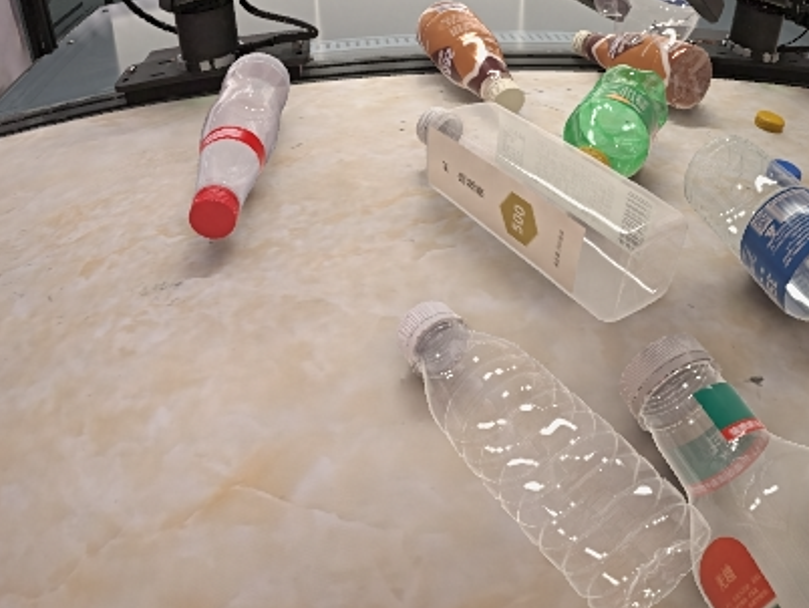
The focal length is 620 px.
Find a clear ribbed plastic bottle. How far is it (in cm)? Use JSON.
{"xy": [580, 492], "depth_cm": 18.8}
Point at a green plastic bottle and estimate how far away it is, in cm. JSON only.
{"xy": [624, 93], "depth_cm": 39.4}
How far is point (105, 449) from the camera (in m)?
0.25
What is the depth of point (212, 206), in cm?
33.4
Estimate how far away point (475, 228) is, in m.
0.38
